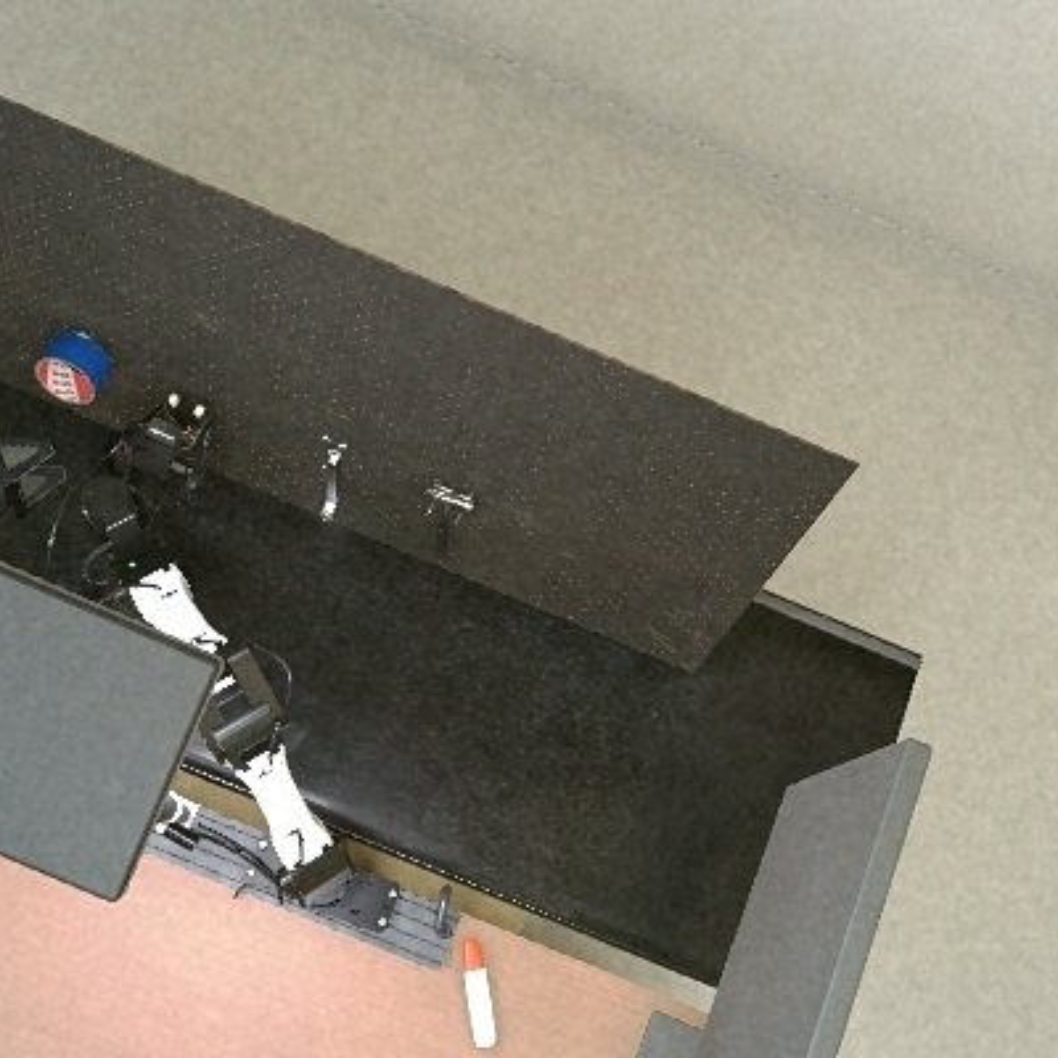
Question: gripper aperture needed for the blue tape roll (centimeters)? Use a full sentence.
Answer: The estimated width of the blue tape roll is 8 cm.

